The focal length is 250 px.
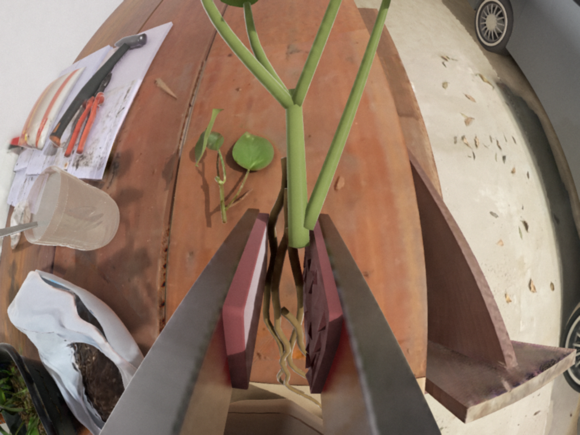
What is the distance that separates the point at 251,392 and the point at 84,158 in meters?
0.426

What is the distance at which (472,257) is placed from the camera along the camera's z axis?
0.354m

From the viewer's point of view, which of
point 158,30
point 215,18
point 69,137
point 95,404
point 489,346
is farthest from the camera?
point 158,30

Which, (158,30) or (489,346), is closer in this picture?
(489,346)

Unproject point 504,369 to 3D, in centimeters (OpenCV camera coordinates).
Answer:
(29.4, 20.8, 20.9)

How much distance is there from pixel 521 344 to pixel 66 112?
958 millimetres

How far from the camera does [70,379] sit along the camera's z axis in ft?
0.628

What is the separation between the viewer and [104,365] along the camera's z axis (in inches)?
8.35

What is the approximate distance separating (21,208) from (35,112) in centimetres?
24.2

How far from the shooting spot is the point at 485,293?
0.298 metres

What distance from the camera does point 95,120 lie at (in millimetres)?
341

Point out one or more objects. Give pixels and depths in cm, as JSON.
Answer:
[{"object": "brown weathered slab", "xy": [470, 401], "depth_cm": 16.8}]

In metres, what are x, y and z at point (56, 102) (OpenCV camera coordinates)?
(-0.533, -0.263, 0.353)

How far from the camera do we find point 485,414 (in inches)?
5.96

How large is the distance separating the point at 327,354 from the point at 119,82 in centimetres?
55.4

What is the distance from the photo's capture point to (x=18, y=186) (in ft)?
1.102

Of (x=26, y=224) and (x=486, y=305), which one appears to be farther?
(x=486, y=305)

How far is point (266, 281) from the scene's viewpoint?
73mm
